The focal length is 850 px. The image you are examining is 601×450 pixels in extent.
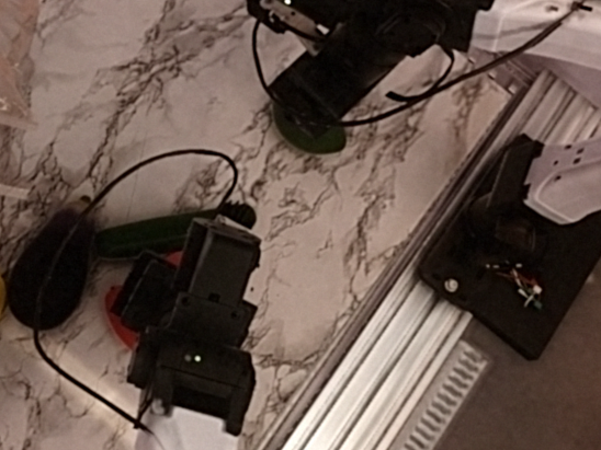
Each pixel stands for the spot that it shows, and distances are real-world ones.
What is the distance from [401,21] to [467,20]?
4.4cm

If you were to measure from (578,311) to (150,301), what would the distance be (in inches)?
20.10

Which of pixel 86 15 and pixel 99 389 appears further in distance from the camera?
pixel 86 15

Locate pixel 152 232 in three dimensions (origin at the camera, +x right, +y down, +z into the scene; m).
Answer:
(-0.149, 0.008, 0.846)

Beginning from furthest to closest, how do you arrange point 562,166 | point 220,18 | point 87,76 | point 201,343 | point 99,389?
1. point 220,18
2. point 87,76
3. point 99,389
4. point 562,166
5. point 201,343

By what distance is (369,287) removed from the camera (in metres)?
0.934

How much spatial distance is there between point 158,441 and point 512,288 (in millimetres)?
533

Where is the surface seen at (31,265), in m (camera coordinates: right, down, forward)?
(-0.251, 0.039, 0.773)

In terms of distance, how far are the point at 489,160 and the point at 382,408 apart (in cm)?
31.4

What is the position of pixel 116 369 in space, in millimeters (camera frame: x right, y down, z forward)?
(-183, 145, 840)

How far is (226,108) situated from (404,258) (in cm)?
25.8

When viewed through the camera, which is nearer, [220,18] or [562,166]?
[562,166]

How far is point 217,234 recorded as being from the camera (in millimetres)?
625

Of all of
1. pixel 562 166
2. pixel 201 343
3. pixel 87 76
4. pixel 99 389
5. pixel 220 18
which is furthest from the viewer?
pixel 220 18

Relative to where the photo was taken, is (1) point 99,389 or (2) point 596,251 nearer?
(1) point 99,389

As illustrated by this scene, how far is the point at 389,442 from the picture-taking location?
90.5 centimetres

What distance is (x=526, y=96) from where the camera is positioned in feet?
3.417

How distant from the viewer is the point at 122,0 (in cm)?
92.4

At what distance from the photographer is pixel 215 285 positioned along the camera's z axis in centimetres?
62.5

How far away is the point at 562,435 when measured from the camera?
96.3cm

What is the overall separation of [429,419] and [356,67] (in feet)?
1.335

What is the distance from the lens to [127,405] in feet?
2.743

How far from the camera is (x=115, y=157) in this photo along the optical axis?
0.885 meters
